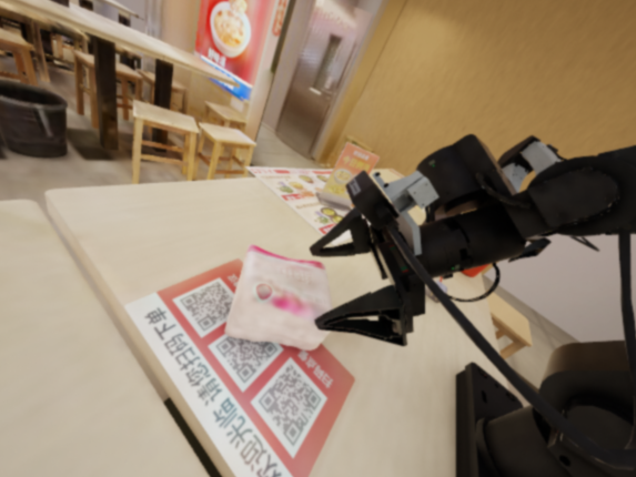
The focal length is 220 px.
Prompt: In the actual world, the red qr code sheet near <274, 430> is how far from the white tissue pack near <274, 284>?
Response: 0.112 m

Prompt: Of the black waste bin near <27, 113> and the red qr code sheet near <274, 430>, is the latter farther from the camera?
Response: no

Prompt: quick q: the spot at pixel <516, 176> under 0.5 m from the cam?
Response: no

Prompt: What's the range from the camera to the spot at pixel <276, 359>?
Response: 0.219 m

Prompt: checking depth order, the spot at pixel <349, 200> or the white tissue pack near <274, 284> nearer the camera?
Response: the white tissue pack near <274, 284>

